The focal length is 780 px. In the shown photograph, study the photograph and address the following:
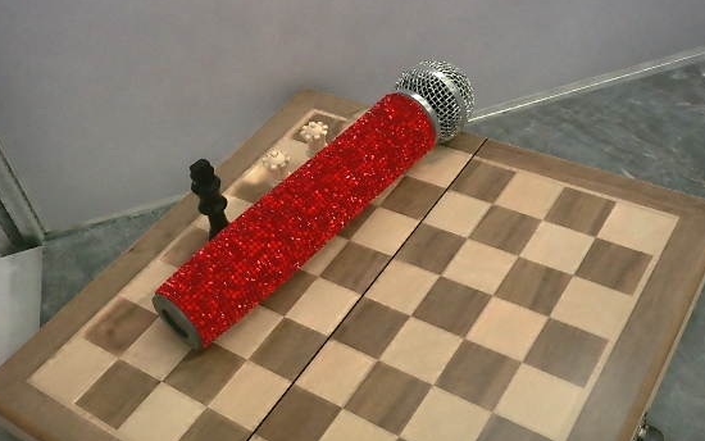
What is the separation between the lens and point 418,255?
0.421 m

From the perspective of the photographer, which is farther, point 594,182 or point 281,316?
point 594,182

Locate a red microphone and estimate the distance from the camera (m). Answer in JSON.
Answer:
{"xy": [262, 268], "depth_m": 0.389}

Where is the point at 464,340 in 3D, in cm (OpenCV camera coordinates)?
(5.4, 5.8, 37.7)

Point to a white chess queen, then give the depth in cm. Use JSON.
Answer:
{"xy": [314, 132], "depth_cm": 44.4}

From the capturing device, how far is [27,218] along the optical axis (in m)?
0.523

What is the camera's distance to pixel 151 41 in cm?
50.3

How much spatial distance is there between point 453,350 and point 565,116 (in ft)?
0.758

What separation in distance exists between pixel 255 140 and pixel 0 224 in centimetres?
17.9

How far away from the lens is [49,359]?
0.401 metres

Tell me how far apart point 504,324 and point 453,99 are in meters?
0.145

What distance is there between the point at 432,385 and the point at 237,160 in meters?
0.212

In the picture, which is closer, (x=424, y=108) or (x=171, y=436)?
(x=171, y=436)

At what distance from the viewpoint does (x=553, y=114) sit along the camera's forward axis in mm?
538

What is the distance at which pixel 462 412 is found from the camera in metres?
0.348

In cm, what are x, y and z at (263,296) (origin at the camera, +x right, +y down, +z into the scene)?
(-4.5, 3.9, 39.7)

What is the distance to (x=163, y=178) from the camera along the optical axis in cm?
57.2

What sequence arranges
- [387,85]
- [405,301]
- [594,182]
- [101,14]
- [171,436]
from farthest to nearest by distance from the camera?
[387,85] → [101,14] → [594,182] → [405,301] → [171,436]

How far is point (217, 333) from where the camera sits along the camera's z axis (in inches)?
15.09
